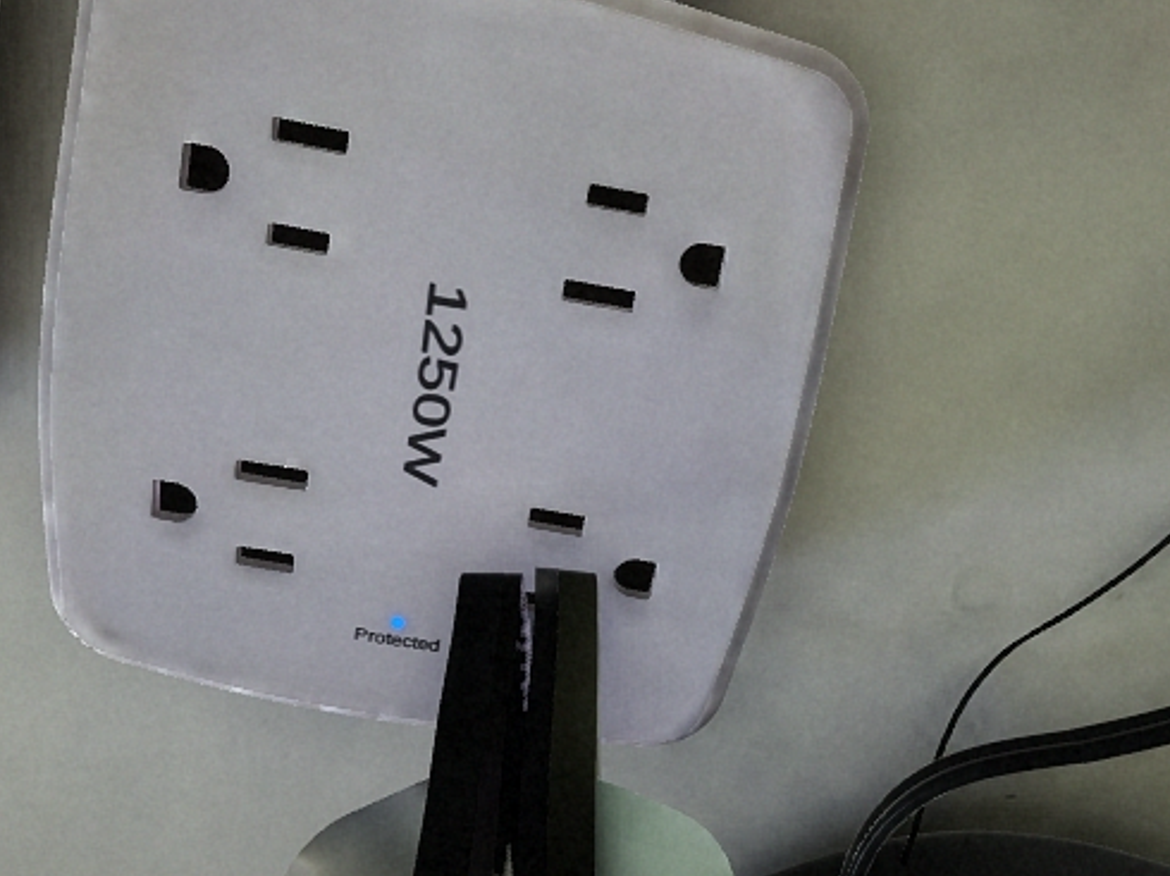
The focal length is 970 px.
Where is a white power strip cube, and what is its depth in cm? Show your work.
Position in the image: (550, 285)
Edges: (48, 262), (814, 405)
Size in the image = √((814 - 48)² + (405 - 262)²) = 779 px
Real size ≈ 9.9 cm
Distance from the camera = focal length · real size / size in the image = 970 · 9.9 / 779 = 12.3 cm
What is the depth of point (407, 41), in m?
0.12
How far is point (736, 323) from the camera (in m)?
0.12
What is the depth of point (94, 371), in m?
0.12
